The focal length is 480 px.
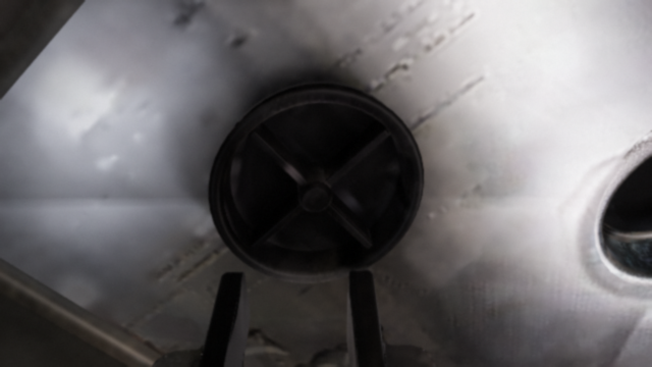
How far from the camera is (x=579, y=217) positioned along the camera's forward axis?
0.782ft

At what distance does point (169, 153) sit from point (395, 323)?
15.1 cm

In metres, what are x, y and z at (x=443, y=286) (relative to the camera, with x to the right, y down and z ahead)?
(0.062, 0.055, 0.255)

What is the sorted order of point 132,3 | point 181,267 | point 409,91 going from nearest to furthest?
point 132,3 → point 409,91 → point 181,267

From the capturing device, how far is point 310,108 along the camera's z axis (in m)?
0.19

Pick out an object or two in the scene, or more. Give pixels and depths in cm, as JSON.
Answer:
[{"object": "sink stopper", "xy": [342, 211], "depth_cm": 20.0}]

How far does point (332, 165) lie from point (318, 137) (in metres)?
0.01

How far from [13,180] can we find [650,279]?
0.33 meters

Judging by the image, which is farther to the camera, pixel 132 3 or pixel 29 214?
pixel 29 214

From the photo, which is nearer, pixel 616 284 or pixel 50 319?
pixel 50 319

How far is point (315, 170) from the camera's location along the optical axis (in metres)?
0.19

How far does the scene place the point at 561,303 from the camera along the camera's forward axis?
26.6cm

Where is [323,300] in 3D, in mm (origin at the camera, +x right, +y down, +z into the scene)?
(-1, 62, 254)

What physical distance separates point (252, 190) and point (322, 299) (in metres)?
0.08

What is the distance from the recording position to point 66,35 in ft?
0.58

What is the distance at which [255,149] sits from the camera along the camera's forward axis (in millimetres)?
195

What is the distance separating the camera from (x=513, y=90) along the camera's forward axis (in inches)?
7.91

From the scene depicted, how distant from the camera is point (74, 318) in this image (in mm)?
247
